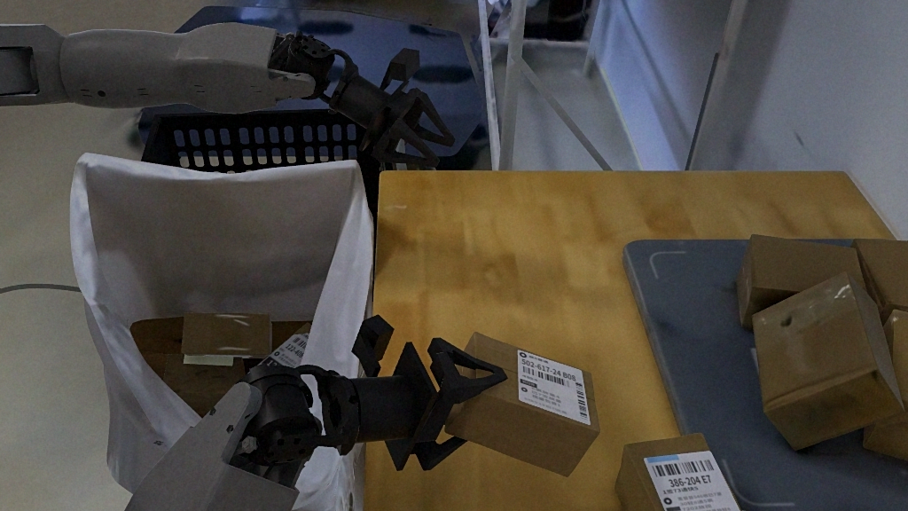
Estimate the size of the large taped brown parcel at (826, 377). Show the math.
Real size ≈ 18.4 cm
Edges: (798, 293), (845, 433)
Size in pixels = √((845 - 798)² + (433 - 293)²) = 148 px
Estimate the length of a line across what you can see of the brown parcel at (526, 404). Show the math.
Real size ≈ 10.5 cm
Edges: (509, 455), (544, 357)
Size in pixels = √((544 - 509)² + (455 - 357)²) = 104 px
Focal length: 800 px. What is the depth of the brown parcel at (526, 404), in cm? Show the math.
Depth = focal length × real size / size in pixels = 800 × 10.5 / 104 = 80.8 cm
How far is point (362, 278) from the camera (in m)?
1.176
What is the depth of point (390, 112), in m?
1.048
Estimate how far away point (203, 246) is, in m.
1.266
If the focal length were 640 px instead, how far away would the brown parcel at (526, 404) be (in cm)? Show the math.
Depth = focal length × real size / size in pixels = 640 × 10.5 / 104 = 64.6 cm
